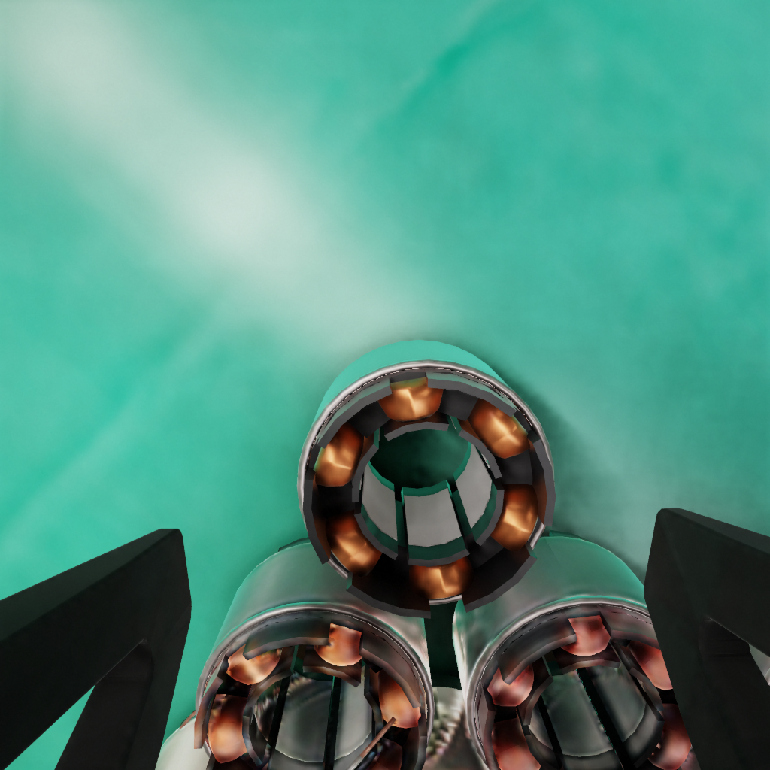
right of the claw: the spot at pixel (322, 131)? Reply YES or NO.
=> NO
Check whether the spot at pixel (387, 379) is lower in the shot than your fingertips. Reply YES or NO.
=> NO.
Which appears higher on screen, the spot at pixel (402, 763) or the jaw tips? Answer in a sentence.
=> The jaw tips are higher in the photo.
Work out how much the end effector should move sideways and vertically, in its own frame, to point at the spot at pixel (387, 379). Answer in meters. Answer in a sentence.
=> To line the gripper up with the spot at pixel (387, 379) in its own frame, it should move 0.004m to the left and 0.016m up.
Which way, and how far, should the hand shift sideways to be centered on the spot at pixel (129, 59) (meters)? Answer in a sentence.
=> The arm's lateral step to align the jaws with the spot at pixel (129, 59) is 0.056m to the left.
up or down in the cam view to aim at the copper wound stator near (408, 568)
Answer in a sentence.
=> To aim directly at the copper wound stator near (408, 568), the end effector must shift, in its own camera frame, down.
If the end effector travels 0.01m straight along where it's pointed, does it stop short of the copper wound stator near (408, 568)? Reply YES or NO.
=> YES
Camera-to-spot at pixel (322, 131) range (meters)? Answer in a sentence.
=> In camera coordinates, the spot at pixel (322, 131) has a depth of 0.134m.
